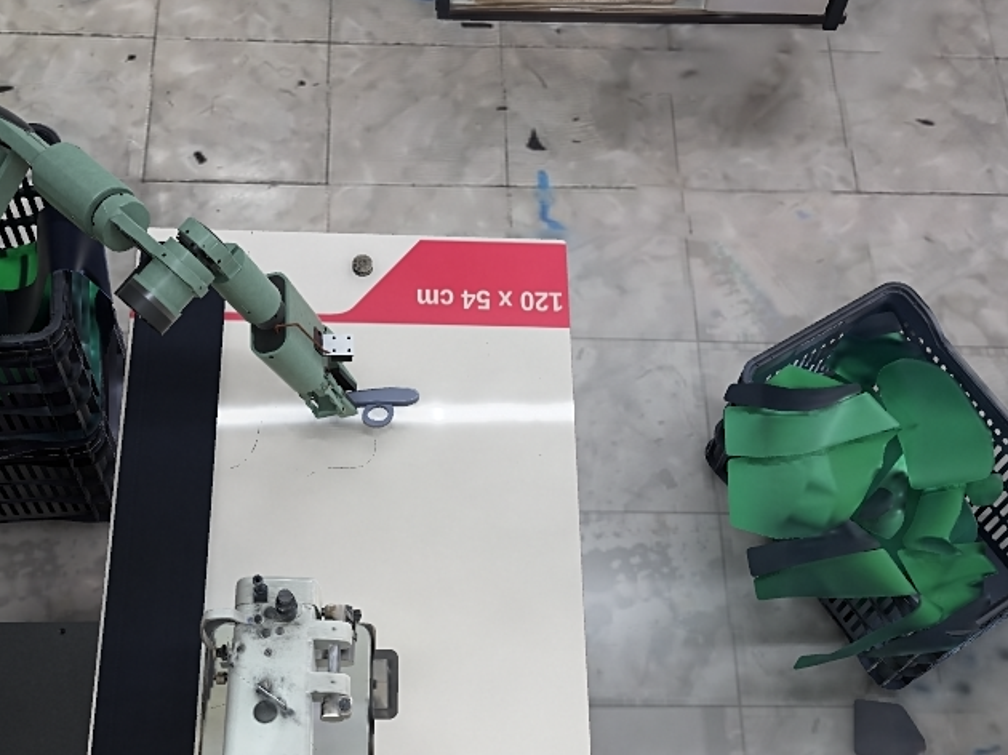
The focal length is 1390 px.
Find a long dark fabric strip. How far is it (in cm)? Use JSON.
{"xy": [149, 562], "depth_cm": 156.3}
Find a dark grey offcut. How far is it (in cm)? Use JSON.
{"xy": [885, 723], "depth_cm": 237.5}
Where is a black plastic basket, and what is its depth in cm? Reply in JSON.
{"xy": [56, 373], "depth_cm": 199.4}
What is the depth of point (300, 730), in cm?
127.8
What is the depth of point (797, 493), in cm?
219.8
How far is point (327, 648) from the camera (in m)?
1.343
